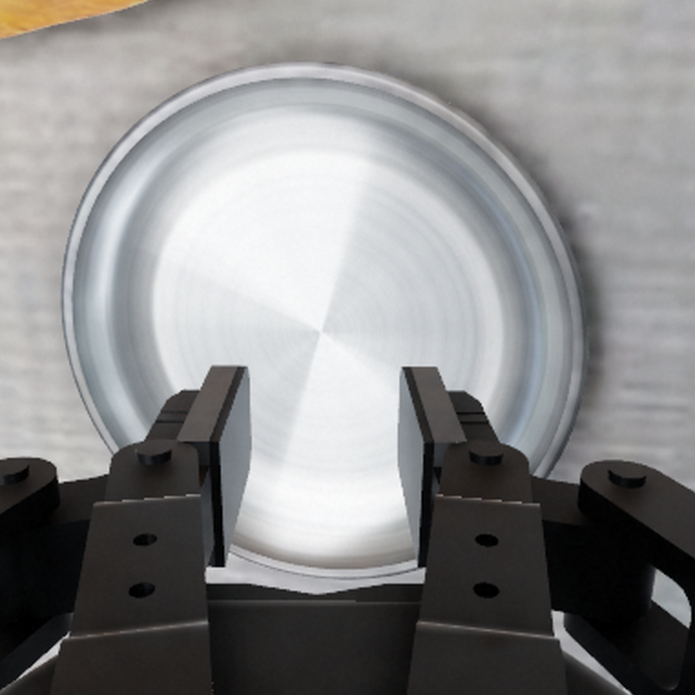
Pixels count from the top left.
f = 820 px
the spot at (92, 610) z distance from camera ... 7.5 centimeters
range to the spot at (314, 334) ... 22.6 centimeters
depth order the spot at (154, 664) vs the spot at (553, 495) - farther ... the spot at (553, 495)
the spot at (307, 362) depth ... 22.9 centimeters
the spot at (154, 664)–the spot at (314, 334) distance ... 16.4 centimeters
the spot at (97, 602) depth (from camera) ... 7.6 centimeters
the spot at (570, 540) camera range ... 11.0 centimeters
